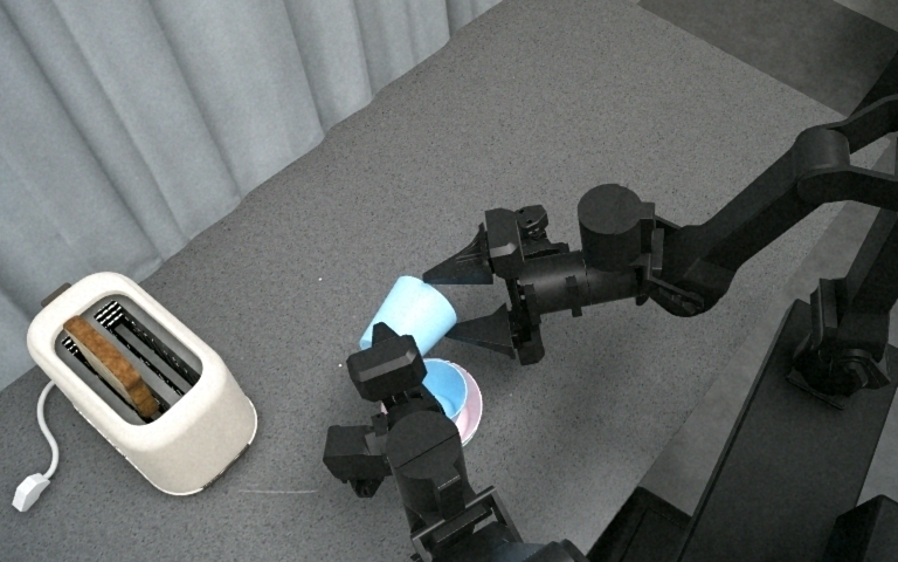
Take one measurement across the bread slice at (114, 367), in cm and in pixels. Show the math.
Physical size ≈ 12.8 cm
Edges: (67, 320), (157, 410)
Size in pixels = √((157 - 67)² + (410 - 320)²) = 127 px
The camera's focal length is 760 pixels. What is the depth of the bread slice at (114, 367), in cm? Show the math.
Depth = focal length · physical size / size in pixels = 760 · 12.8 / 127 = 76.6 cm
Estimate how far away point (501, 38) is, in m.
1.27
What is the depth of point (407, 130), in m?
1.16
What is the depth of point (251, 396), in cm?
93.2
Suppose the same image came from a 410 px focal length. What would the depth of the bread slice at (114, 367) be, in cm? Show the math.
Depth = focal length · physical size / size in pixels = 410 · 12.8 / 127 = 41.3 cm
